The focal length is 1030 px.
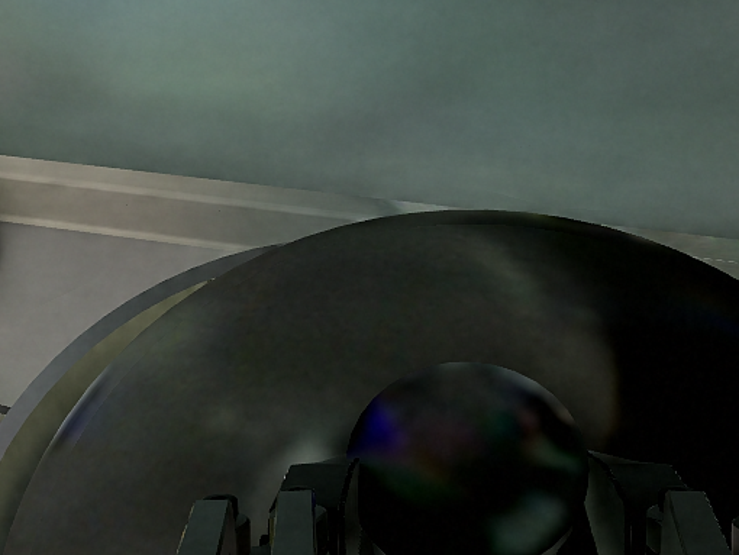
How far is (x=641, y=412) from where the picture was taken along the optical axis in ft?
0.85

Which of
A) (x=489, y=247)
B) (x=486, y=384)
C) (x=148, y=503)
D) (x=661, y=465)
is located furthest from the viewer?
(x=489, y=247)

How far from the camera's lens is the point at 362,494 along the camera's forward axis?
20.9 centimetres

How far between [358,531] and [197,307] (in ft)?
0.41

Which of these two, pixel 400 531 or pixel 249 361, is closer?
pixel 400 531

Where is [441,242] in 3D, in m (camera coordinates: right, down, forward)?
(0.022, -0.011, 0.318)

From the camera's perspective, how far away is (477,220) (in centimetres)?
32.9

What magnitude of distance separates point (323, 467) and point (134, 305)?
197 millimetres

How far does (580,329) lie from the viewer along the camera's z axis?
28.0cm

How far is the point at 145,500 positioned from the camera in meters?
0.26

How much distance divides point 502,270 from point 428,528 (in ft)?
0.38

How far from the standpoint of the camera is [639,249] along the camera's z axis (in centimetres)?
31.7

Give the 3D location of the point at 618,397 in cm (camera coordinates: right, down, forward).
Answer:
(6.3, 3.1, 26.2)

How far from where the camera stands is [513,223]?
0.33 m

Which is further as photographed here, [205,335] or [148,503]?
[205,335]

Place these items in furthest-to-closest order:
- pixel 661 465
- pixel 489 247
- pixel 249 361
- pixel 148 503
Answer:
pixel 489 247, pixel 249 361, pixel 148 503, pixel 661 465

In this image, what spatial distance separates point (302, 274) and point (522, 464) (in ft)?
0.40

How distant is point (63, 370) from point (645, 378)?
20.7 cm

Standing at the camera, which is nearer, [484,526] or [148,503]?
[484,526]

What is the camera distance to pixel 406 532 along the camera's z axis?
0.665ft

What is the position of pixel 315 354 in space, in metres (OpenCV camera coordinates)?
(-0.015, 0.021, 0.280)

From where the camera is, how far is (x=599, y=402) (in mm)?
261
